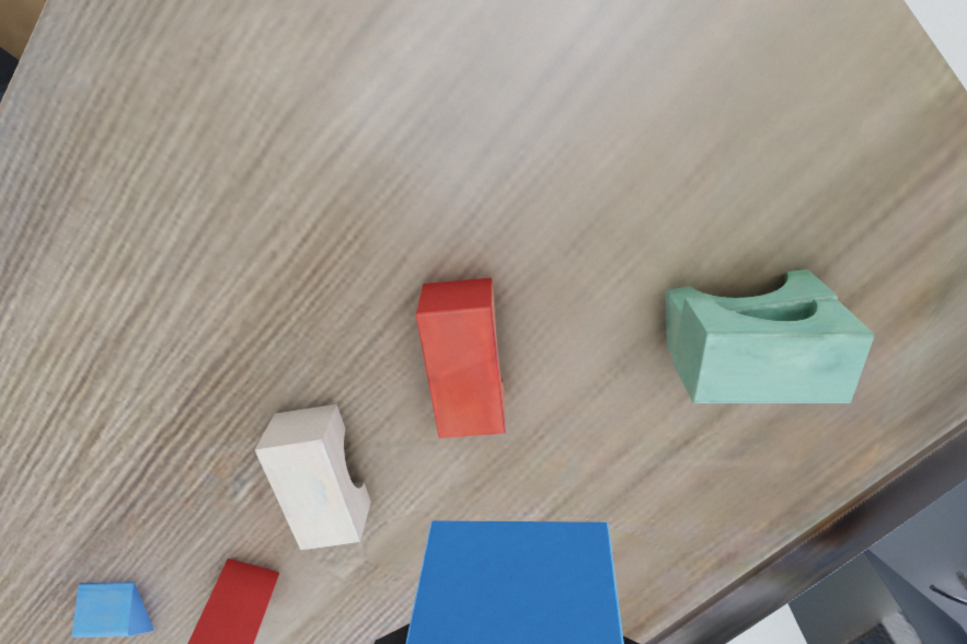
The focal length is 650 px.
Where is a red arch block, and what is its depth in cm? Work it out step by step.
Pixel: (470, 380)
Edges: (452, 281), (469, 435)
Size in pixels = sqrt((469 - 452)^2 + (435 - 281)^2) = 155 px
True size: about 6.6 cm
Depth = focal length * true size / size in pixels = 650 * 6.6 / 155 = 27.7 cm
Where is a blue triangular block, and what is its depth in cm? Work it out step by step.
Pixel: (125, 600)
Edges: (112, 582), (113, 636)
Size in pixels = sqrt((113 - 112)^2 + (636 - 582)^2) = 54 px
True size: about 2.8 cm
Depth = focal length * true size / size in pixels = 650 * 2.8 / 54 = 33.7 cm
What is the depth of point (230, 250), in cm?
26.3
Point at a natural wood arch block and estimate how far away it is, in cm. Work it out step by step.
Pixel: (319, 509)
Edges: (290, 411), (337, 545)
Size in pixels = sqrt((337 - 290)^2 + (545 - 411)^2) = 142 px
True size: about 6.8 cm
Depth = focal length * true size / size in pixels = 650 * 6.8 / 142 = 31.1 cm
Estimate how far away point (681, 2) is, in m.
0.225
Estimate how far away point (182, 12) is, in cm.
22.0
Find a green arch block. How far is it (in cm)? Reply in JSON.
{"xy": [761, 374], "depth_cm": 23.3}
